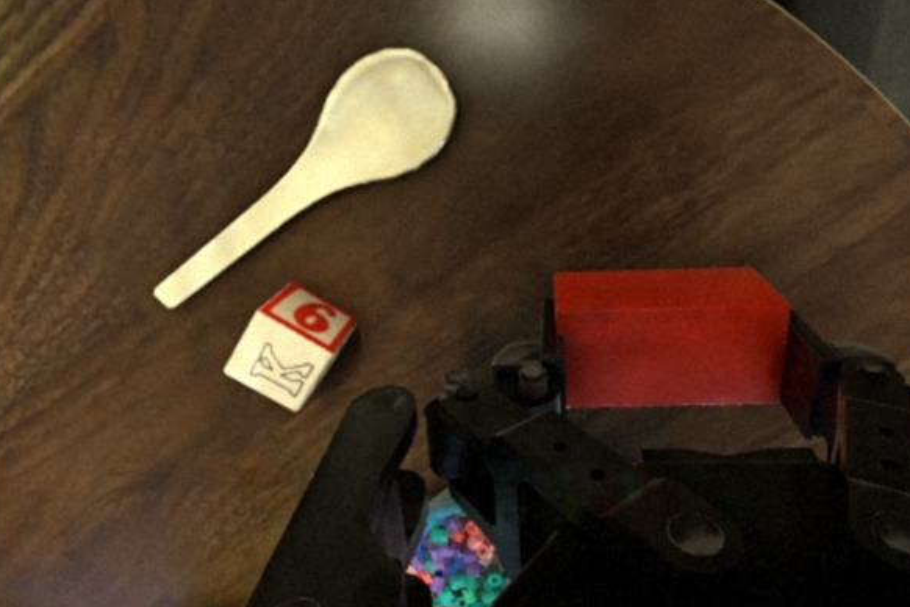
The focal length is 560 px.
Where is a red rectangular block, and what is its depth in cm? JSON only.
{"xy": [655, 341], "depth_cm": 14.6}
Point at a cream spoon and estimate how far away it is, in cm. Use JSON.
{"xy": [415, 104], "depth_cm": 19.3}
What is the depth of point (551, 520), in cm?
10.6
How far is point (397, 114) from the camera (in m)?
0.196
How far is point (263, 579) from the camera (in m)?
0.075
